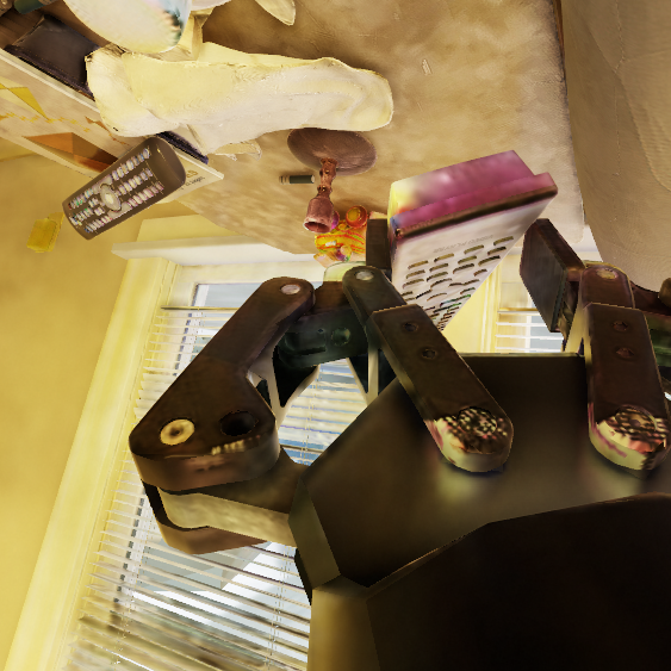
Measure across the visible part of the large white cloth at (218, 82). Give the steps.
True size ≈ 23.3 cm
Opposite edges: (89, 54), (389, 121)
Size in the image = √((389 - 89)² + (121 - 54)²) = 307 px
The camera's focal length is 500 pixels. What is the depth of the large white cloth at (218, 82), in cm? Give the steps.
Distance from the camera = focal length · true size / size in the image = 500 · 23.3 / 307 = 37.9 cm
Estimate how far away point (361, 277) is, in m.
0.127
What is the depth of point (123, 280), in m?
1.159
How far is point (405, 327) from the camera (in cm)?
10.2
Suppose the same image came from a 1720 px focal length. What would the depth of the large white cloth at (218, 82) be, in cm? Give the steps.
Distance from the camera = focal length · true size / size in the image = 1720 · 23.3 / 307 = 130.5 cm
